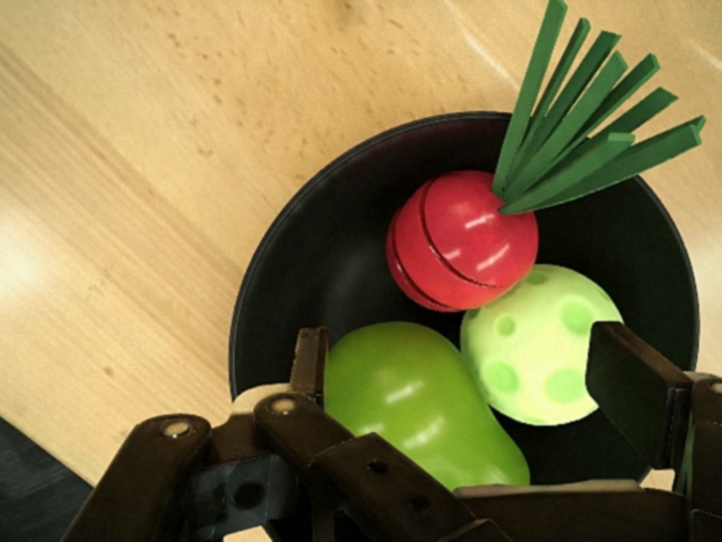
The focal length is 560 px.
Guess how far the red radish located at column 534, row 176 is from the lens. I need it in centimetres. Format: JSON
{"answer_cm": 18}
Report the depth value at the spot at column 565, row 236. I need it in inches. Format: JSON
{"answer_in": 9}
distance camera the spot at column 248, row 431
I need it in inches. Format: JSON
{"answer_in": 4}
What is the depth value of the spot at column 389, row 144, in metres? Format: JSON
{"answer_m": 0.19}
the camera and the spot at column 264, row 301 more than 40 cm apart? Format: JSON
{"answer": false}
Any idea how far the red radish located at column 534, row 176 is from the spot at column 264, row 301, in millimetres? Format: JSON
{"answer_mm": 106}
